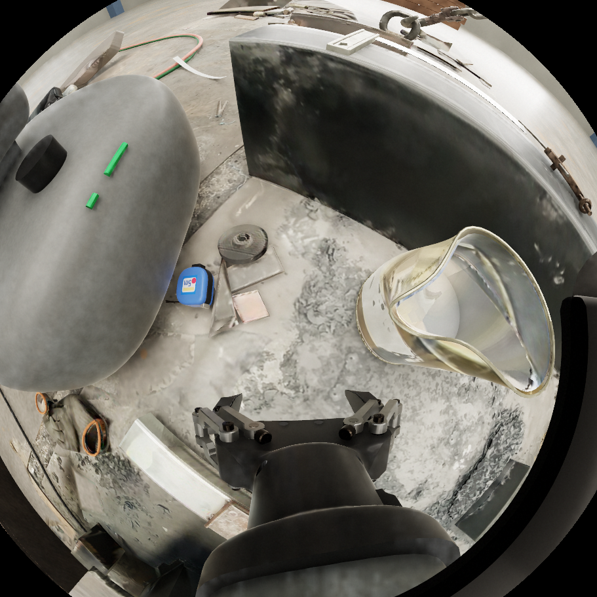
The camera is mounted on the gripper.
depth of the yellowish open container @ (440, 311) (centimetres)	32
the grey gloves @ (62, 417) z distance from camera (centimetres)	28
the yellowish open container @ (440, 311)–the small triangular offcut @ (221, 311) distance (centimetres)	32
farthest of the point at (518, 358) and the blue tape measure @ (193, 293)	blue tape measure @ (193, 293)
